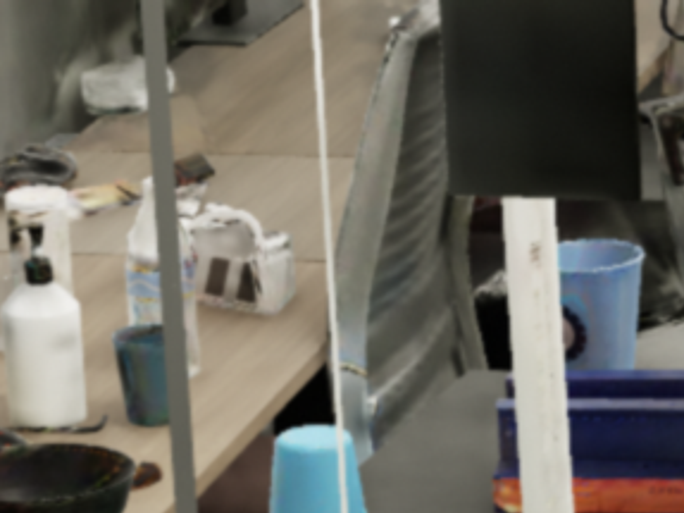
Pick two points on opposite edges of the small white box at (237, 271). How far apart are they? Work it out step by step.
Actual size ≈ 10.5 cm
Edges: (237, 209), (237, 309)
Size in pixels = 309 − 209 = 100 px
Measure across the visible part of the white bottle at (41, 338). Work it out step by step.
Actual size ≈ 19.6 cm
Edges: (33, 222), (48, 426)
Size in pixels = √((48 − 33)² + (426 − 222)²) = 205 px
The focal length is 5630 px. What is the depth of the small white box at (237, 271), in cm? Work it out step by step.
Distance = focal length × actual size ÷ size in pixels = 5630 × 10.5 ÷ 100 = 591.1 cm
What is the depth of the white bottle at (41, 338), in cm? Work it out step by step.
Distance = focal length × actual size ÷ size in pixels = 5630 × 19.6 ÷ 205 = 538.3 cm
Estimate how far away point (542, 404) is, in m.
3.626
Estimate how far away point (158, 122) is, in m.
3.199
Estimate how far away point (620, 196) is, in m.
3.285
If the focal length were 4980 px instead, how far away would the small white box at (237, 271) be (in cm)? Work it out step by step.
Distance = focal length × actual size ÷ size in pixels = 4980 × 10.5 ÷ 100 = 522.9 cm
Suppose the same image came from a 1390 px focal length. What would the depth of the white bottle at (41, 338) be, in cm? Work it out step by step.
Distance = focal length × actual size ÷ size in pixels = 1390 × 19.6 ÷ 205 = 132.9 cm
